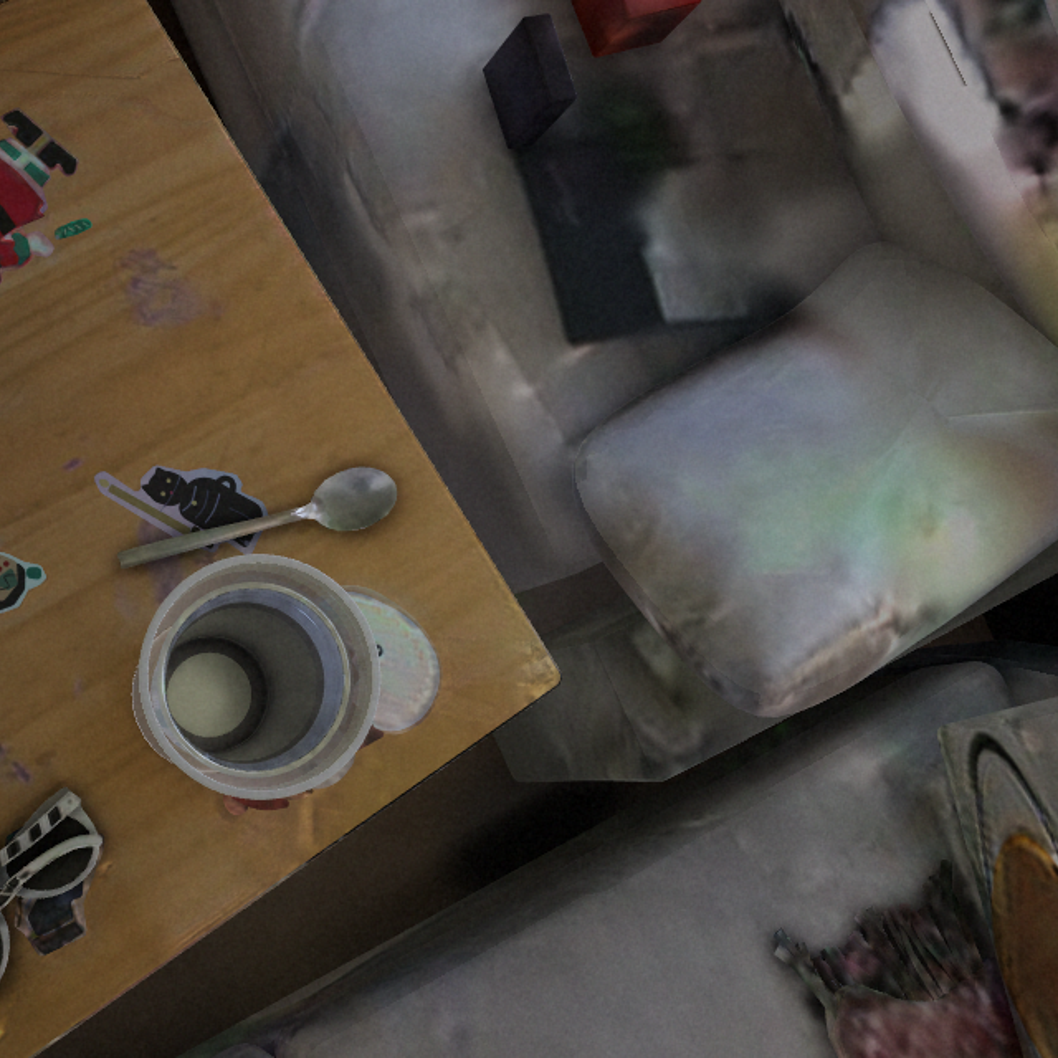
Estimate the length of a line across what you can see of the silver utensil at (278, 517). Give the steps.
True span ≈ 16.3 cm
Edge pixels: (119, 557), (396, 488)
Apparent span = √((396 − 119)² + (557 − 488)²) = 285 px
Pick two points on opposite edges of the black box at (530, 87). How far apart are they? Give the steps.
True span ≈ 10.1 cm
Edge pixels: (512, 31), (545, 130)
Apparent span = √((545 − 512)² + (130 − 31)²) = 104 px
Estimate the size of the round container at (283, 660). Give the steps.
True span ≈ 9.5 cm
Edge pixels: (209, 767), (297, 592)
Apparent span = √((297 − 209)² + (767 − 592)²) = 196 px
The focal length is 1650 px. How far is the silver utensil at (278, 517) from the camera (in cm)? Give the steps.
Depth = focal length × true span ÷ apparent span = 1650 × 16.3 ÷ 285 = 94.4 cm
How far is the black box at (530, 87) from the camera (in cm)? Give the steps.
Depth = focal length × true span ÷ apparent span = 1650 × 10.1 ÷ 104 = 160.2 cm
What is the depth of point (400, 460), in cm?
98.1
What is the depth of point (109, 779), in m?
0.89
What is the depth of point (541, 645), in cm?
99.5
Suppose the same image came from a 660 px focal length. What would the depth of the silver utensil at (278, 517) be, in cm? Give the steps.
Depth = focal length × true span ÷ apparent span = 660 × 16.3 ÷ 285 = 37.7 cm
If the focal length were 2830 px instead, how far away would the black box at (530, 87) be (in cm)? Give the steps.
Depth = focal length × true span ÷ apparent span = 2830 × 10.1 ÷ 104 = 274.8 cm
